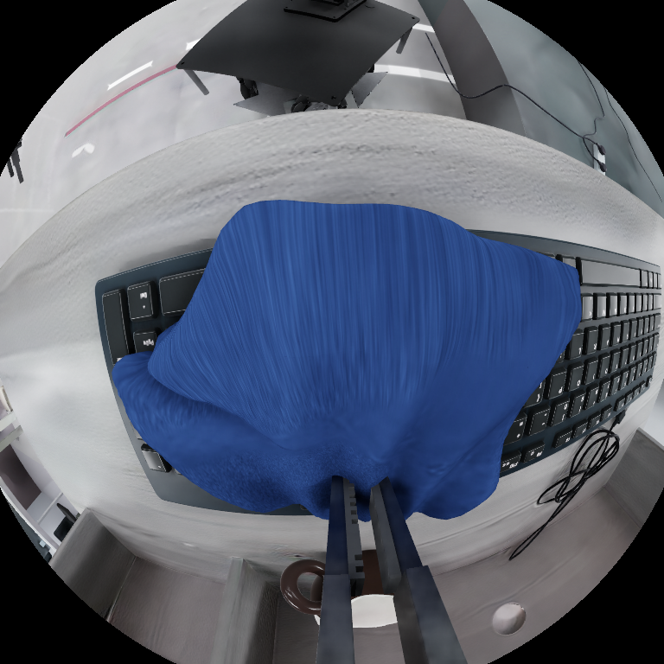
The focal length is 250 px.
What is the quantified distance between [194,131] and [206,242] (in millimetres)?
992

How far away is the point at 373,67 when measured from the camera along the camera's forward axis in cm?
48.1

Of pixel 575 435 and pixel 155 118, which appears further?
pixel 155 118

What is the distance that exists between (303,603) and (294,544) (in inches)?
2.29

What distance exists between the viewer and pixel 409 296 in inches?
2.50

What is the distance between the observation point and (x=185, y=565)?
0.194 metres

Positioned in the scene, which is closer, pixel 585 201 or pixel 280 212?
pixel 280 212

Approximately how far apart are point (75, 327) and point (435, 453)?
20.6 cm

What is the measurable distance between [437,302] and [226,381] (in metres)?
0.066

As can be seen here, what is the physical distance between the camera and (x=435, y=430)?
78 millimetres

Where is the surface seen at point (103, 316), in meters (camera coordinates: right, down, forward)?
(-0.110, -0.007, 0.086)

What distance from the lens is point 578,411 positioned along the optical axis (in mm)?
96

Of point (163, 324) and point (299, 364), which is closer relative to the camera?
point (299, 364)

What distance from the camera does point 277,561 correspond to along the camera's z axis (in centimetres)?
17.2

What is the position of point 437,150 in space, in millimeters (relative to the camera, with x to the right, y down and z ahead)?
(47, -80, 85)

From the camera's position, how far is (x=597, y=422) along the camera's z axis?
99 mm

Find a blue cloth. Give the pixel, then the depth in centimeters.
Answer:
(328,320), 6.6 centimeters

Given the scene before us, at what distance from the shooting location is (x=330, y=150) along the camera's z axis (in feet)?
0.280

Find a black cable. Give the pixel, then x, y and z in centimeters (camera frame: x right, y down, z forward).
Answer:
(592, 444), at (24.4, 10.6, 12.8)
